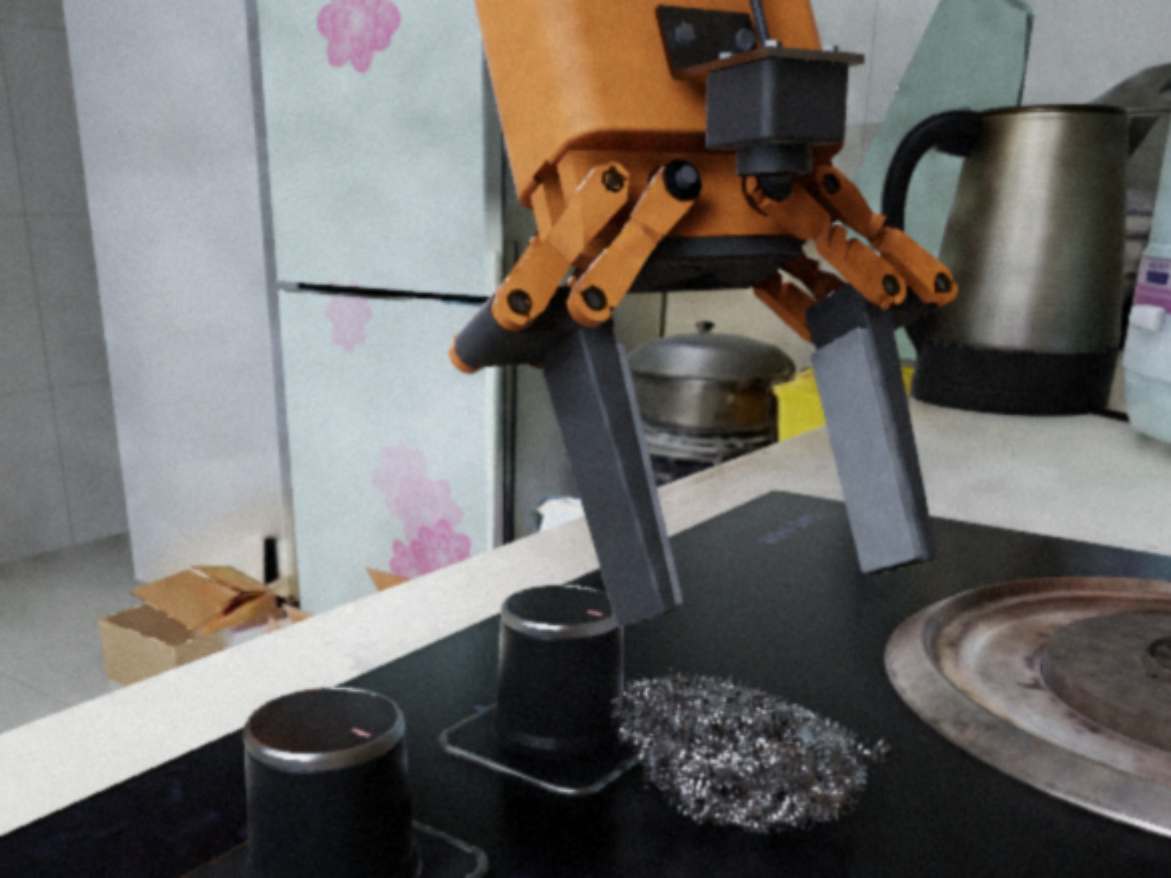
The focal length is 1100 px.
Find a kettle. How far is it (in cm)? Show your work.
Pixel: (1005, 243)
Edge pixels: (979, 388), (1029, 104)
Apparent size = √((1029 - 979)² + (388 - 104)²) = 288 px
Actual size ≈ 21.2 cm
Depth = focal length × actual size / apparent size = 1100 × 21.2 / 288 = 81.0 cm
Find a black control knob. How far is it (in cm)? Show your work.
Pixel: (337, 858)
Edge pixels: (247, 806), (410, 804)
Apparent size = √((410 - 247)² + (806 - 804)²) = 163 px
Actual size ≈ 3.6 cm
Depth = focal length × actual size / apparent size = 1100 × 3.6 / 163 = 24.3 cm
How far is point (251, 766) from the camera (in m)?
0.239
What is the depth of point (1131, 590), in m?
0.445
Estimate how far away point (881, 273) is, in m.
0.287
